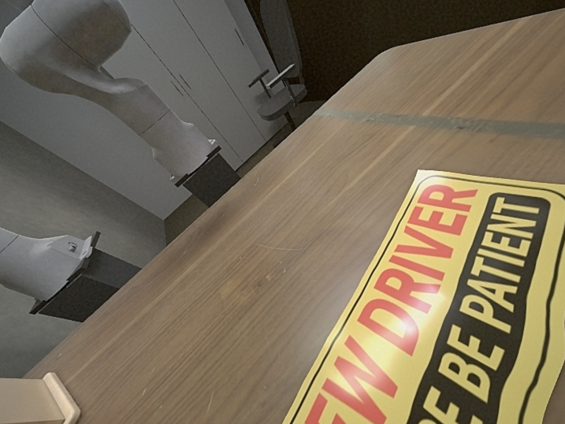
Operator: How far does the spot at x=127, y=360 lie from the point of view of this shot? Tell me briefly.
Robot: In this image, the depth of the spot at x=127, y=360 is roughly 247 mm.
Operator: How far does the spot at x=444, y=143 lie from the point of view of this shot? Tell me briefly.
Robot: In this image, the depth of the spot at x=444, y=143 is roughly 211 mm.
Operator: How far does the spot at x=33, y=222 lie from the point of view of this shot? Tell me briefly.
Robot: In this image, the depth of the spot at x=33, y=222 is roughly 1244 mm.
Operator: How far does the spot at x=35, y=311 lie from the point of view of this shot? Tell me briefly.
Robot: In this image, the depth of the spot at x=35, y=311 is roughly 522 mm.
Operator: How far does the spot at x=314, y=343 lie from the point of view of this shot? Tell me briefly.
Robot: In this image, the depth of the spot at x=314, y=343 is roughly 156 mm.
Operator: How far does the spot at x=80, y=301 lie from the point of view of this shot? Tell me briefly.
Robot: In this image, the depth of the spot at x=80, y=301 is roughly 558 mm.
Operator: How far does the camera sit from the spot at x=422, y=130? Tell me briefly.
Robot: The distance from the camera to the spot at x=422, y=130 is 237 mm.
